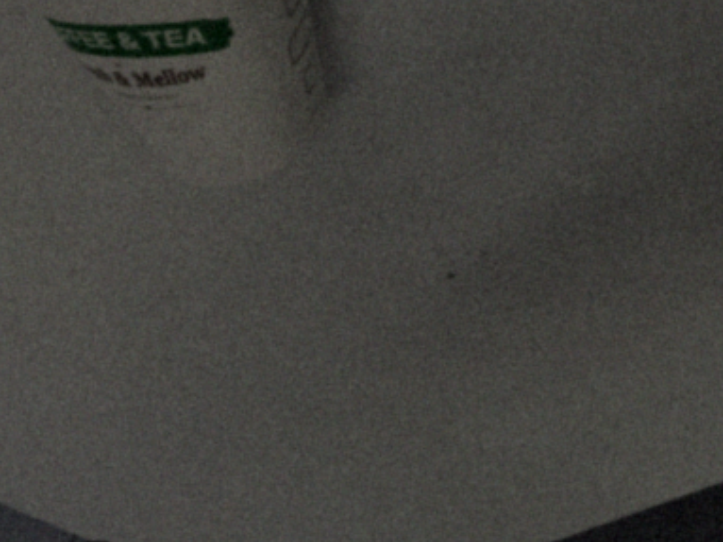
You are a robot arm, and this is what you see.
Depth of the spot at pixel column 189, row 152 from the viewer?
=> It's about 9.9in away.
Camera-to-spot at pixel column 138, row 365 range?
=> Roughly 17.1in.
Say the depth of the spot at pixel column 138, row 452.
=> It's roughly 19.5in from the lens.
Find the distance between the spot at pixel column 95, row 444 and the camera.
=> Depth: 19.5in.
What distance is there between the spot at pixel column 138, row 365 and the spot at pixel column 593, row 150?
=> Approximately 10.0in.
